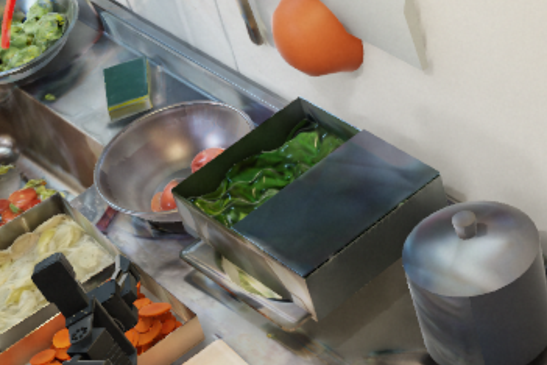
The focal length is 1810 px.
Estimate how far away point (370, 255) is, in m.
2.410
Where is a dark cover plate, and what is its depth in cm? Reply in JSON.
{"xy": [381, 180], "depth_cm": 244.8}
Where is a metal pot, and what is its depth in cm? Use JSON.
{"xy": [508, 318], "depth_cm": 226.3}
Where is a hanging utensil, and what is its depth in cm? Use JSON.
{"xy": [254, 31], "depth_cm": 270.3}
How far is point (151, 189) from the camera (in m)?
2.809
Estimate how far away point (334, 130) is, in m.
2.615
